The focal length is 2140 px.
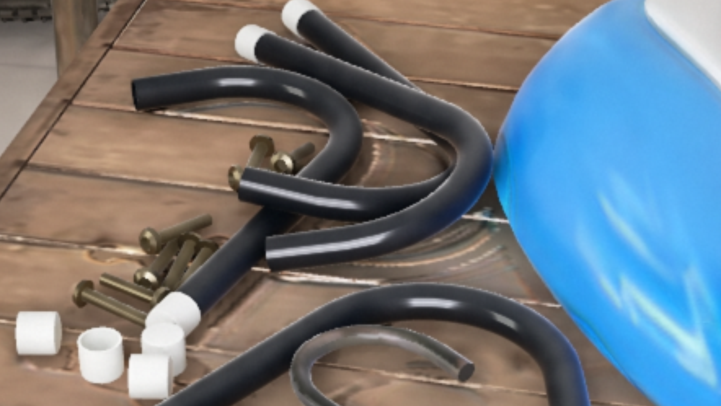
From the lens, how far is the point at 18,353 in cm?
70.6

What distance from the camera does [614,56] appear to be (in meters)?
0.77

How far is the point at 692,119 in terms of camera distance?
72.6 cm

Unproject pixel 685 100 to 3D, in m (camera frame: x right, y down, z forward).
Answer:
(0.111, -0.035, 0.735)

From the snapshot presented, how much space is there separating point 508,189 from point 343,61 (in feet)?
0.42

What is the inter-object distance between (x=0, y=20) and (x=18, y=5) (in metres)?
0.02

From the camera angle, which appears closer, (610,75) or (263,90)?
(610,75)

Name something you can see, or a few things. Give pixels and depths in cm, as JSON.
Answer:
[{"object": "white cap", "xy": [95, 341], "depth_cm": 70.4}, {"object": "short black hook", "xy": [436, 212], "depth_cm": 74.6}, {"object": "brass screw", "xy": [119, 286], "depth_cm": 73.8}]

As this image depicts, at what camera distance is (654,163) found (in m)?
0.72

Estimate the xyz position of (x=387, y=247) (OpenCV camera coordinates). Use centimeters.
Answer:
(0.9, 1.5, 74.2)

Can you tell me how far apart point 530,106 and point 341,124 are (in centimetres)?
7.8

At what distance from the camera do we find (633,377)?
68.5 cm

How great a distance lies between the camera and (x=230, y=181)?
793 millimetres

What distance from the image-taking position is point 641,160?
72.1cm

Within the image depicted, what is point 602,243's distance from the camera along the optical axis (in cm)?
71.0

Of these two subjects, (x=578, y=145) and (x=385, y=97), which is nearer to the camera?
(x=578, y=145)

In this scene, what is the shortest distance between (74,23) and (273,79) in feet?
0.90

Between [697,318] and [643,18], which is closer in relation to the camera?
[697,318]
